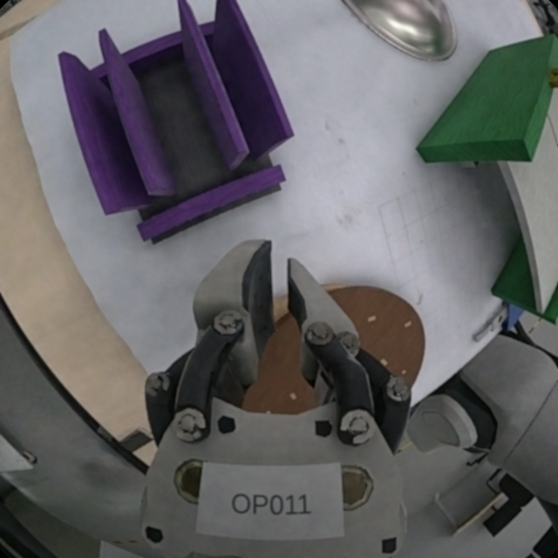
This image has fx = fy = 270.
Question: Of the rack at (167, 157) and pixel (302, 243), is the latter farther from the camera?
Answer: yes

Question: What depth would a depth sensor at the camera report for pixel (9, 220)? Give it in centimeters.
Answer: approximately 12.9 cm

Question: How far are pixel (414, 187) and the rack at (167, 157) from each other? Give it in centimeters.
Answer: approximately 17.8 cm

